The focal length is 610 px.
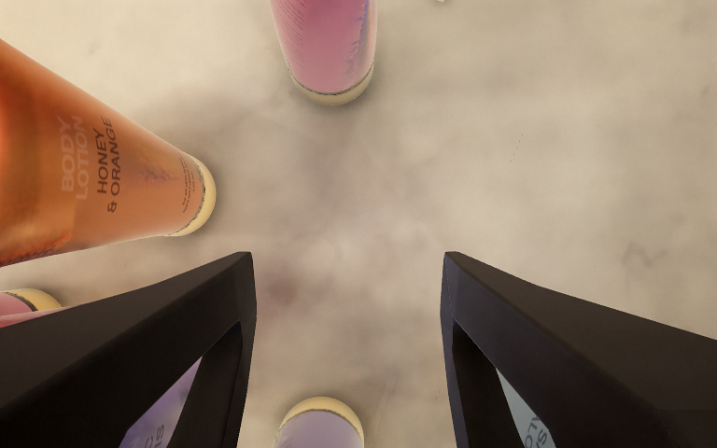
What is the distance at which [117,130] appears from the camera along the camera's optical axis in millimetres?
231

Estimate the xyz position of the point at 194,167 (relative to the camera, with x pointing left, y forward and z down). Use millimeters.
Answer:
(83, 310, -29)

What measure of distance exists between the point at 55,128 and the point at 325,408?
7.66 inches

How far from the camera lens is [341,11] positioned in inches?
7.74

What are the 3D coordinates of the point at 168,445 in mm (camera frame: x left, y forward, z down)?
(29, 92, 33)

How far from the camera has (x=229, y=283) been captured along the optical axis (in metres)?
0.09

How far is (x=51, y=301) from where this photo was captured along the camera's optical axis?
1.108ft

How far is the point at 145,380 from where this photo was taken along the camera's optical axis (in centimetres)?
6.2

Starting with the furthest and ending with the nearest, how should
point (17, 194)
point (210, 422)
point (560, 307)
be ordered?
1. point (17, 194)
2. point (210, 422)
3. point (560, 307)

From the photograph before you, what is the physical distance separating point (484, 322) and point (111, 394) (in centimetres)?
4.7

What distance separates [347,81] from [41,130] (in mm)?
152

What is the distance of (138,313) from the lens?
0.07 meters

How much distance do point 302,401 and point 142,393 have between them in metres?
0.29

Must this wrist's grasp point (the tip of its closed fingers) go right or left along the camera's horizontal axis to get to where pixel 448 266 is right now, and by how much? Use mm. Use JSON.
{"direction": "right", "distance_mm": 18}

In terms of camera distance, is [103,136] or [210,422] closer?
[210,422]

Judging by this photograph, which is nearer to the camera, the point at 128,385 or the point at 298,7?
the point at 128,385

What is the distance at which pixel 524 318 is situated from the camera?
65 mm

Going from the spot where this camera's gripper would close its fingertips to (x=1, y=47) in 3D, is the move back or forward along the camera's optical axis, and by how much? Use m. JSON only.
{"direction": "forward", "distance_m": 0.063}

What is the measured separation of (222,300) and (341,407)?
10.06 inches

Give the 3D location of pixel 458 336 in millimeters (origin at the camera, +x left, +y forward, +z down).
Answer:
(-17, 104, 19)

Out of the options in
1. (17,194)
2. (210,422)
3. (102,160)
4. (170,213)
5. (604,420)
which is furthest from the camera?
(170,213)

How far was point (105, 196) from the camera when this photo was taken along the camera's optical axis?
218 millimetres

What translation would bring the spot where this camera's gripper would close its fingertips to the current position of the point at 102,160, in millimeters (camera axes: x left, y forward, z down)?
(88, 99, -34)

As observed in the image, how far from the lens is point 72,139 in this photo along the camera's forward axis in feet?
0.65

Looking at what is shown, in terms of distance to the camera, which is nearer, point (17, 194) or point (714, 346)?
point (714, 346)

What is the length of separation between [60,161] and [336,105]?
18.0 centimetres

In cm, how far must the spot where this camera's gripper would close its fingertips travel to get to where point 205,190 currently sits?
22.2
